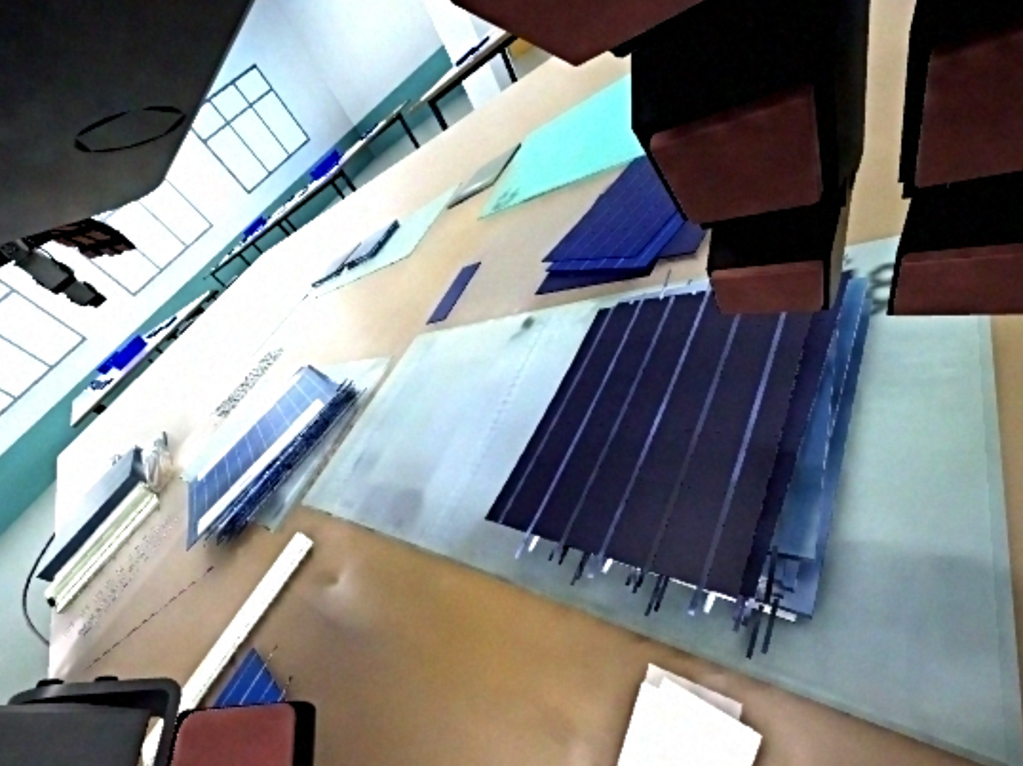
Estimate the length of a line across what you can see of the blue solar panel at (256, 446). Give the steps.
True size ~ 21.0 cm
Edge pixels: (188, 517), (321, 379)
Size in pixels = sqrt((321 - 188)**2 + (517 - 379)**2) = 192 px
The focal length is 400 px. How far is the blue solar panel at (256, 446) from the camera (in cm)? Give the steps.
Depth = focal length * true size / size in pixels = 400 * 21.0 / 192 = 43.8 cm
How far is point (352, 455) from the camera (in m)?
0.384
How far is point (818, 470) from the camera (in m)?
0.139
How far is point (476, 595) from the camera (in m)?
0.220
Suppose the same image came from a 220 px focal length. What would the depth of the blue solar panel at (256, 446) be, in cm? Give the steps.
Depth = focal length * true size / size in pixels = 220 * 21.0 / 192 = 24.1 cm
